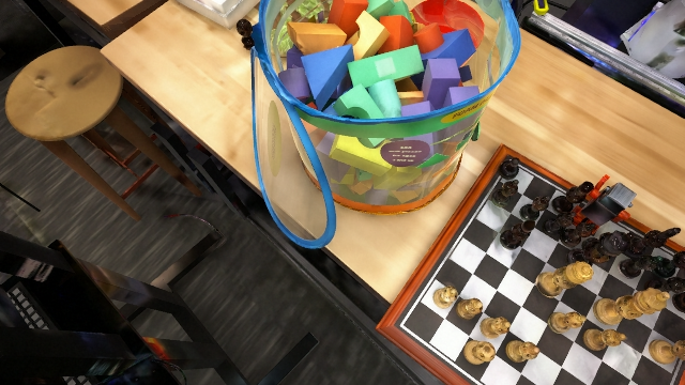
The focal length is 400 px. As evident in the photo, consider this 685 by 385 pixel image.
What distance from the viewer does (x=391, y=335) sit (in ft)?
1.820

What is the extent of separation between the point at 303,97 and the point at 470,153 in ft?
1.090

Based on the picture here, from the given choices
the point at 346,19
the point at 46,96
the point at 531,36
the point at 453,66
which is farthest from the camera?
the point at 46,96

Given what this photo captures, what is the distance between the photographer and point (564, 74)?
74.8 cm

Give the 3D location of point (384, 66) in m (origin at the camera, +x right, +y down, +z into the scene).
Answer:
(0.056, -0.166, 0.523)

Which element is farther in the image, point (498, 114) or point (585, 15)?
point (585, 15)

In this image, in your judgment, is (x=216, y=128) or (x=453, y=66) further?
(x=216, y=128)

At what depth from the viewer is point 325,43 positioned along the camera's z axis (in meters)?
0.534

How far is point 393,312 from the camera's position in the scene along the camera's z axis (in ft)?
1.856

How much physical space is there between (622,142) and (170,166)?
1.381 m

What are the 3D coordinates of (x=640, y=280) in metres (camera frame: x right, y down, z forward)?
(0.433, 0.128, 0.575)

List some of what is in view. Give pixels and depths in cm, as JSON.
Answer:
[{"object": "stool", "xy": [77, 105], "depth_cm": 114.3}, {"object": "blue foam triangular block", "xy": [332, 60], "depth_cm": 49.6}]

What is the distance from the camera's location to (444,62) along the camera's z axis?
509 millimetres

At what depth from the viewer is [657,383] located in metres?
0.521

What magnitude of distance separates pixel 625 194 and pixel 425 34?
1.126 ft

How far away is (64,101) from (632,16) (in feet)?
5.033

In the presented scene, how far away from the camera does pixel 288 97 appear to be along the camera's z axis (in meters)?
0.398

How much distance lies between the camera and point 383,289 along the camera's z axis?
59.8cm
